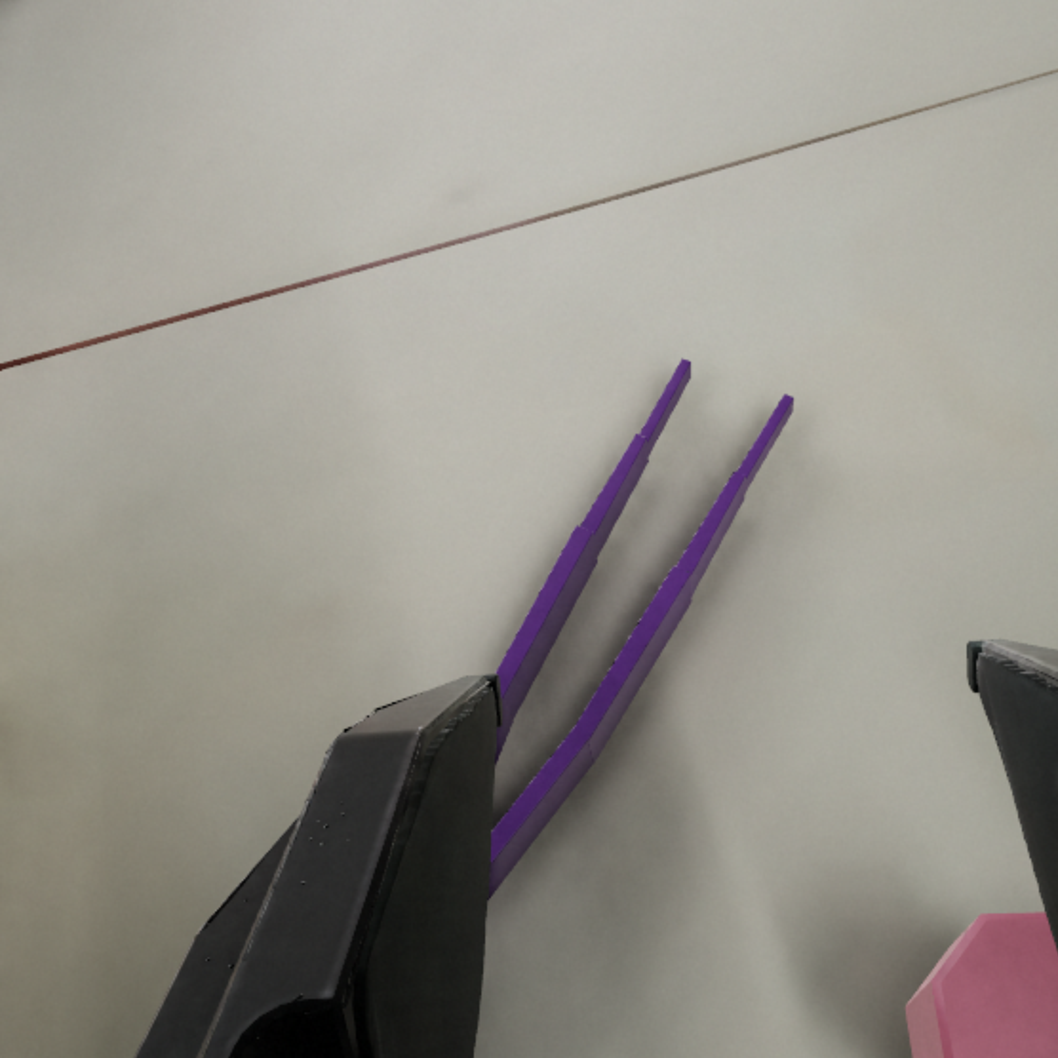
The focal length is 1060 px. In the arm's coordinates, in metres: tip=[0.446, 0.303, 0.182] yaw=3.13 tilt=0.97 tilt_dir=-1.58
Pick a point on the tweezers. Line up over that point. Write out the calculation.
Tweezers: pixel (507, 851)
Where the gripper would land: (721, 885)
Gap right in the picture ≈ -0.035 m
Gap up in the picture ≈ 0.006 m
Picture right, in the arm's axes = (cos(yaw), sin(yaw)) = (cos(3.13), sin(3.13)) = (-1.000, 0.012)
Picture up, in the arm's axes = (-sin(yaw), cos(yaw)) = (-0.012, -1.000)
Move = gap right · picture right + gap up · picture up = -0.035 · (-1.000, 0.012) + 0.006 · (-0.012, -1.000) = (0.035, -0.006) m
Target = tip + move = (0.446, 0.303) + (0.035, -0.006) = (0.481, 0.297) m
Length of the move = √(0.035² + (-0.006)²) = 0.036 m
Lined up before moving (within 0.02 m)? 0.036 ≥ 0.02, so no
